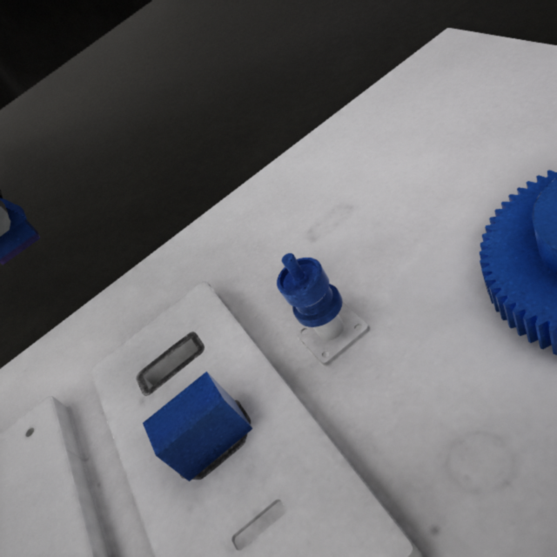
**Question:** what depth is the small blue stepped cylinder at (294, 280) at
I need it in millimeters.
**Answer:** 151 mm

**Question:** I wonder if the spot at pixel (526, 128) is further away from the camera than the spot at pixel (363, 347).
**Answer:** Yep

**Question:** Which is farther from the spot the photo was taken from, the spot at pixel (10, 319) or the spot at pixel (193, 486)?
**Answer:** The spot at pixel (10, 319)

**Question:** Say the depth of the spot at pixel (108, 228). I need it in millimeters.
**Answer:** 288 mm

**Question:** Estimate the camera's range to the spot at pixel (407, 500). I need it in millimeters.
**Answer:** 126 mm

**Question:** Range to the spot at pixel (160, 269) (millimeters)?
**Answer:** 231 mm

